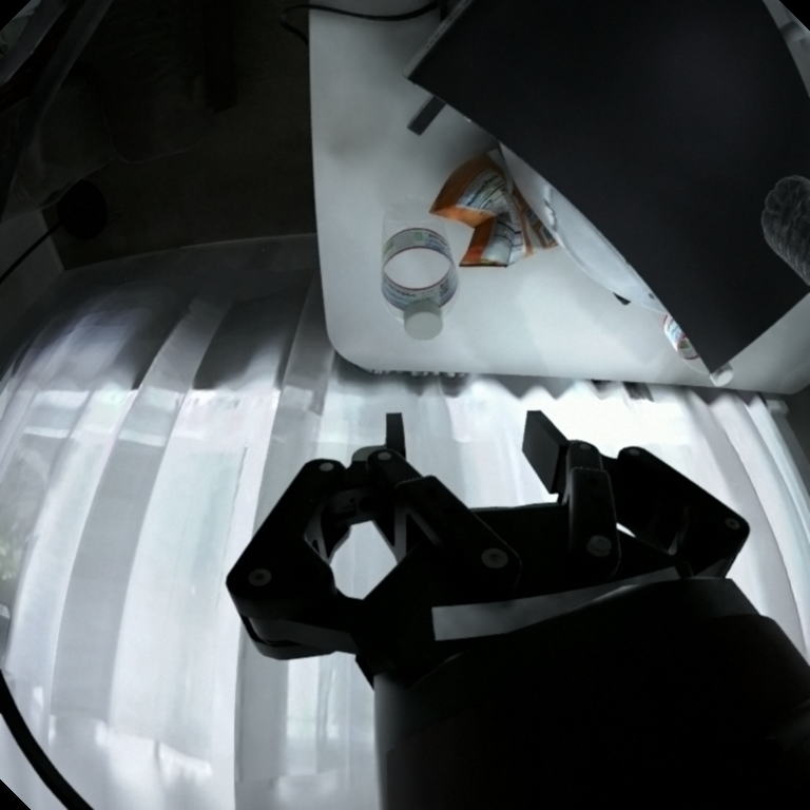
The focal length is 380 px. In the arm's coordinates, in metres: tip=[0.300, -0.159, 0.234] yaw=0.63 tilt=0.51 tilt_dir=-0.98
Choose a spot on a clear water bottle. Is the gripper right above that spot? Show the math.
Clear water bottle: at (422, 251)
Going straight down, the gripper lands at: (437, 269)
Error right in the picture ≈ -0.010 m
Error up in the picture ≈ 0.006 m
Picture right, in the arm's axes = (cos(yaw), sin(yaw)) = (cos(0.63), sin(0.63)) = (0.808, 0.589)
Picture up, in the arm's axes = (-sin(yaw), cos(yaw)) = (-0.589, 0.808)
Move = error right * picture right + error up * picture up = -0.010 * (0.808, 0.589) + 0.006 * (-0.589, 0.808) = (-0.012, -0.001) m
Goal = tip + move = (0.300, -0.159) + (-0.012, -0.001) = (0.288, -0.160) m
Distance to move = sqrt((-0.012)^2 + (-0.001)^2) = 0.012 m
Lined up (within 0.02 m)? 0.012 < 0.02, so yes
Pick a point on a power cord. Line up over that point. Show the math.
Power cord: at (400, 17)
Going straight down, the gripper lands at: (437, 269)
Error right in the picture ≈ -0.028 m
Error up in the picture ≈ 0.190 m
Picture right, in the arm's axes = (cos(yaw), sin(yaw)) = (cos(0.63), sin(0.63)) = (0.808, 0.589)
Picture up, in the arm's axes = (-sin(yaw), cos(yaw)) = (-0.589, 0.808)
Move = error right * picture right + error up * picture up = -0.028 * (0.808, 0.589) + 0.190 * (-0.589, 0.808) = (-0.135, 0.137) m
Goal = tip + move = (0.300, -0.159) + (-0.135, 0.137) = (0.165, -0.022) m
Distance to move = sqrt((-0.135)^2 + 0.137^2) = 0.192 m
Lined up already (within 0.02 m)? 0.192 >= 0.02, so no
